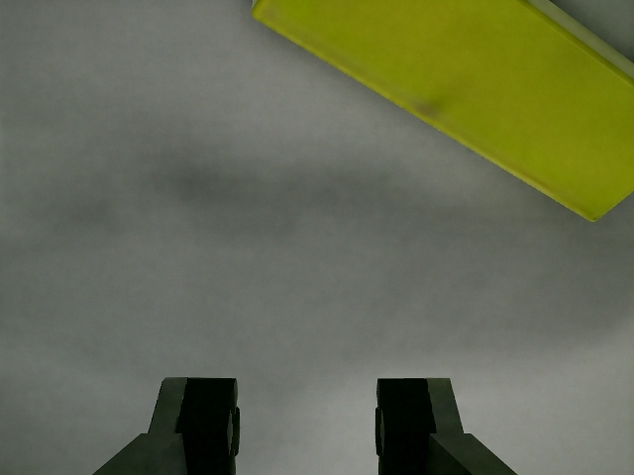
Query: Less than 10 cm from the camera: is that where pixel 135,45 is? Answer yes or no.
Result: No.
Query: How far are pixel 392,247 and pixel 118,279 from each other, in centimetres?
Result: About 7.4 cm.
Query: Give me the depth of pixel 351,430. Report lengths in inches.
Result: About 9.6 in.
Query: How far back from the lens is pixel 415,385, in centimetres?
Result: About 14.1 cm.
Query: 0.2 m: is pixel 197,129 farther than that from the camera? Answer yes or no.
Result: No.
